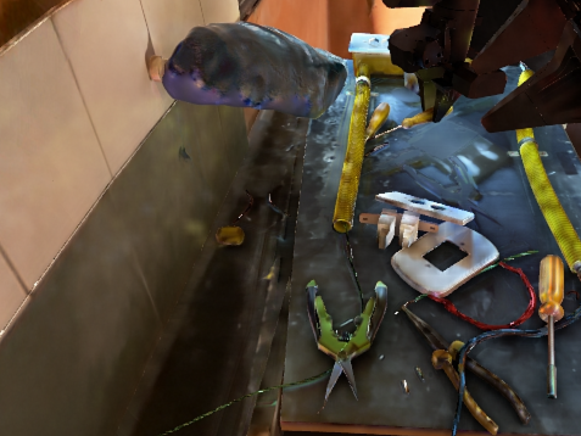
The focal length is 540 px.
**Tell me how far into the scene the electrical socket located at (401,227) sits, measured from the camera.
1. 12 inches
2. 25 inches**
2

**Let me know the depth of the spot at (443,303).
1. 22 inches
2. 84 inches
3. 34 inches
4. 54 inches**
1

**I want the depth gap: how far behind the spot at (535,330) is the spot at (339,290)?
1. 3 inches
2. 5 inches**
1

